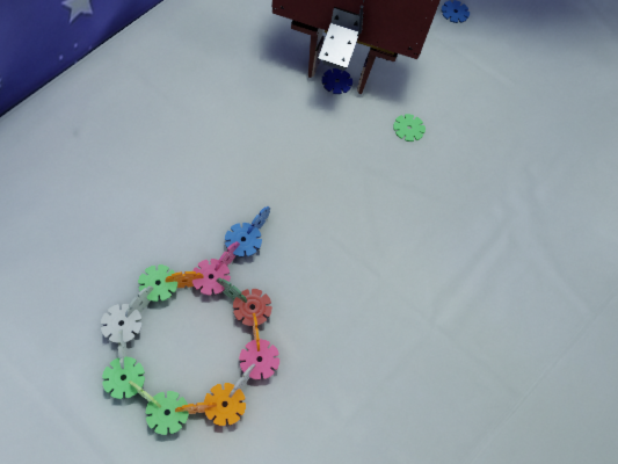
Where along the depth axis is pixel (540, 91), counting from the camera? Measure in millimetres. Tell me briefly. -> I'd estimate 683 millimetres.
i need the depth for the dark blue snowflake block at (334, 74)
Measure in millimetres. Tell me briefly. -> Roughly 660 millimetres.
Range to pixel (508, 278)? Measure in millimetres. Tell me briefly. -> Close to 580 millimetres.
